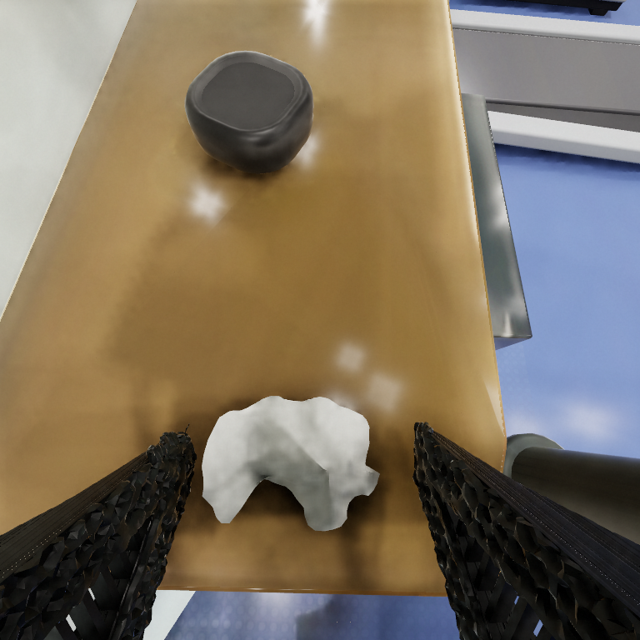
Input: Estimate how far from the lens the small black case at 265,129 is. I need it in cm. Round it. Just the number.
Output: 12
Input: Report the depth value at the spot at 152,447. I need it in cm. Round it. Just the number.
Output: 7
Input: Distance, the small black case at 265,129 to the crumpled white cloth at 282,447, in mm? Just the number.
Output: 127
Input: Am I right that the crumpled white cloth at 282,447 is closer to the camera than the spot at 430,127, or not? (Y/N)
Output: Y
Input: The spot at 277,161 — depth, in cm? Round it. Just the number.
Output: 14
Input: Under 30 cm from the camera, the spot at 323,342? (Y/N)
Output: Y
